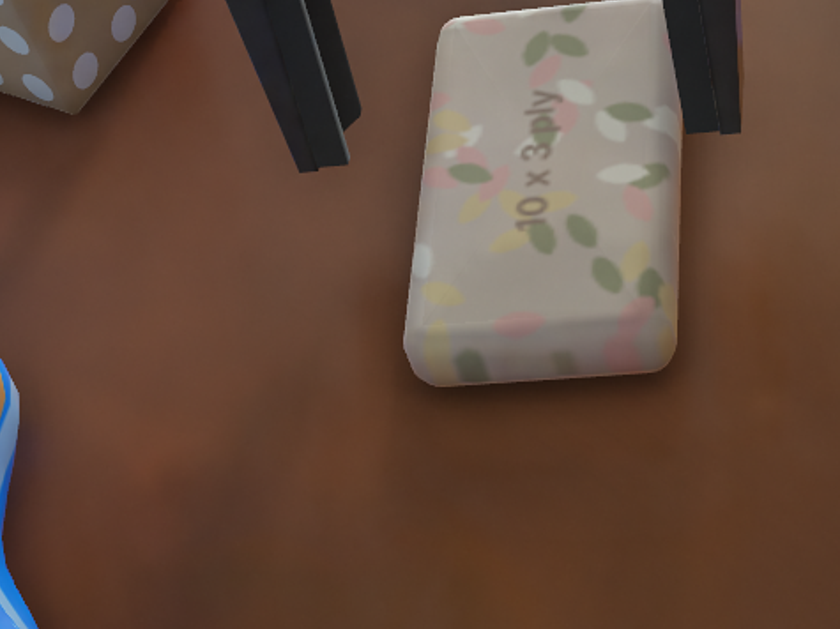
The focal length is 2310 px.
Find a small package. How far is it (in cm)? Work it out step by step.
Position in the image: (542, 122)
Edges: (421, 188), (680, 194)
Apparent size = sqrt((680 - 421)^2 + (194 - 188)^2) = 259 px
Real size ≈ 6.1 cm
Depth = focal length * real size / apparent size = 2310 * 6.1 / 259 = 54.4 cm
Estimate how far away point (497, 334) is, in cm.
51.5
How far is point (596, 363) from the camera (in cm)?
51.4
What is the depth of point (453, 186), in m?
0.544
